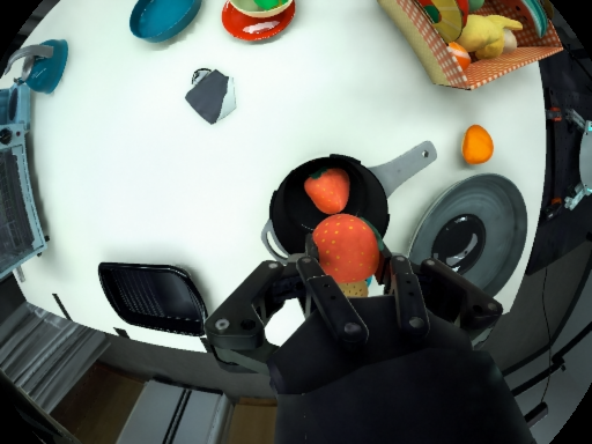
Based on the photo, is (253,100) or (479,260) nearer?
(253,100)

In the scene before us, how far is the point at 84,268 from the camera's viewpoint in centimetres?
37.3

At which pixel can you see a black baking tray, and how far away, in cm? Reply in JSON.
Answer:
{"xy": [163, 311], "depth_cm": 38.3}

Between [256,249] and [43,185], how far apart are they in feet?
1.829

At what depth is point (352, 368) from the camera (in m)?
0.064

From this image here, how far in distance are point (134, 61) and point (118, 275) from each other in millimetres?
392

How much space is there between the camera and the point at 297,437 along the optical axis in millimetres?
38

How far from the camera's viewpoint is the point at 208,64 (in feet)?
0.784

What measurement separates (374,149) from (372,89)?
7.7cm

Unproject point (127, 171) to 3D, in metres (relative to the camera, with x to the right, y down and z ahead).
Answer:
(-0.265, -0.079, 0.293)

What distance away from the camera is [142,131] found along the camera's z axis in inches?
10.68

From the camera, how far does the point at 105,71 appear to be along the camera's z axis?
0.234 meters

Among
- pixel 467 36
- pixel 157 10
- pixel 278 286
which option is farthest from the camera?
pixel 157 10

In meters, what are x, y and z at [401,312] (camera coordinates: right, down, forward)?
(0.041, 0.035, 0.079)

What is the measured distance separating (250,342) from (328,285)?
41 millimetres

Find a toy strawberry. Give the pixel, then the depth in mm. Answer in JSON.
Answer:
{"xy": [338, 257], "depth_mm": 139}

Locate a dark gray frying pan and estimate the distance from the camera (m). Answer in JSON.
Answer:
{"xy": [483, 190], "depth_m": 0.266}

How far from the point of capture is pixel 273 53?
9.20 inches

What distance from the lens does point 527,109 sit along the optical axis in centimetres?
21.7

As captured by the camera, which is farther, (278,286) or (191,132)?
(191,132)

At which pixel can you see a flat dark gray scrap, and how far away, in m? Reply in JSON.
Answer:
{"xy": [212, 88], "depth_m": 0.248}
